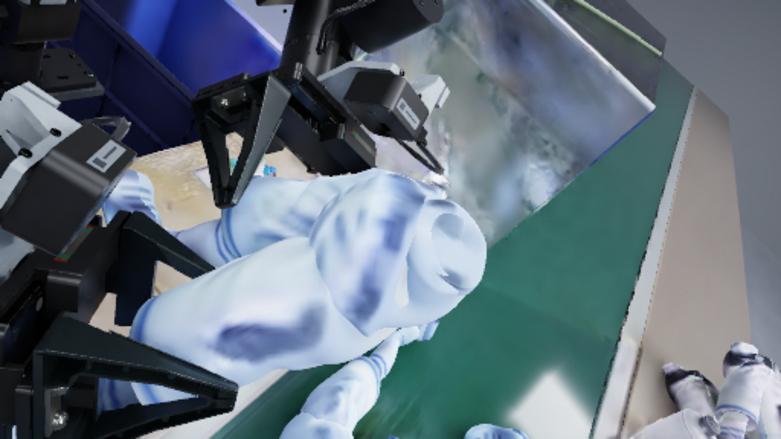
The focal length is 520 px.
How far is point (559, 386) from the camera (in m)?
0.915
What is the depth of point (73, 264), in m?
0.236
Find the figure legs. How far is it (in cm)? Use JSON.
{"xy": [275, 246], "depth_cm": 25.6}
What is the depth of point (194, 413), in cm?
23.9
